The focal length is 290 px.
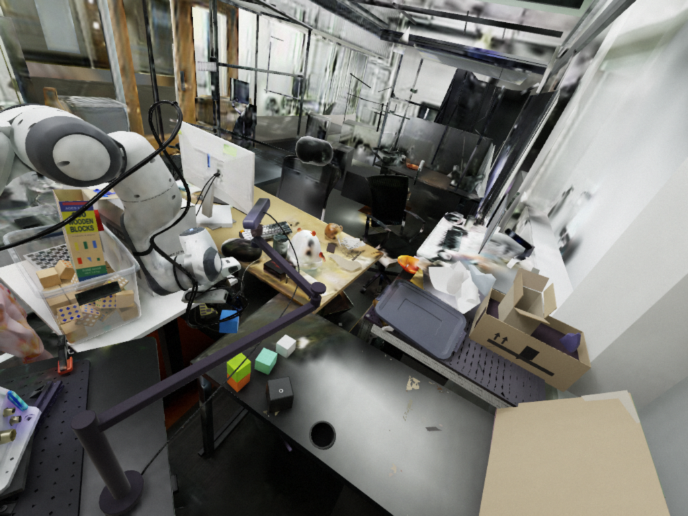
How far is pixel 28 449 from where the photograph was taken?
559 millimetres

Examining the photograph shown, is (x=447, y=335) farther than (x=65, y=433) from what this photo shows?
Yes

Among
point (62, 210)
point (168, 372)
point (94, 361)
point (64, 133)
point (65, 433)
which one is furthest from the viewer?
point (168, 372)

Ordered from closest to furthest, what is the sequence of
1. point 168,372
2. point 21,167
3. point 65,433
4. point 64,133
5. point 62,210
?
point 64,133 < point 21,167 < point 65,433 < point 62,210 < point 168,372

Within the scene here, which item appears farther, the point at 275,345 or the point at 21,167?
the point at 275,345

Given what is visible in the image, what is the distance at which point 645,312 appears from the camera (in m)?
1.012

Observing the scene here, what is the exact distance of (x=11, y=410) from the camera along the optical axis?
1.799ft

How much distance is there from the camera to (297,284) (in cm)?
76.4

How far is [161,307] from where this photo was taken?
49.99 inches

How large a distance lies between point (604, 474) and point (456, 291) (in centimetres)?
75.0

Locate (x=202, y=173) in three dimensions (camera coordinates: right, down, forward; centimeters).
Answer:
(-82.5, -49.6, 168.1)

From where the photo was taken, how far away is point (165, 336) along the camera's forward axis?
4.538 feet

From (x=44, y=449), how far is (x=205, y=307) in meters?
1.620

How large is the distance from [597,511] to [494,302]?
0.831 meters

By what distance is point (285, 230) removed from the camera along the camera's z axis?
1.813 metres

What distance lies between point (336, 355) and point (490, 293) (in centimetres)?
81.0

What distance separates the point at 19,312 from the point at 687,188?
96.22 inches

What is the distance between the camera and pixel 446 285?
139.4 centimetres

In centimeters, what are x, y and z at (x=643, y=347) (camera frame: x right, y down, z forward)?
(109.3, 32.7, 105.0)

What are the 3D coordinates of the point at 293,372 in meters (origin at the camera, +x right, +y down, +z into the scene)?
(-0.187, 0.428, 1.077)

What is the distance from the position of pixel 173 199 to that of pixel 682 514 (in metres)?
1.602

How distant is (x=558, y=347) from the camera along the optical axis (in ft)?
3.959
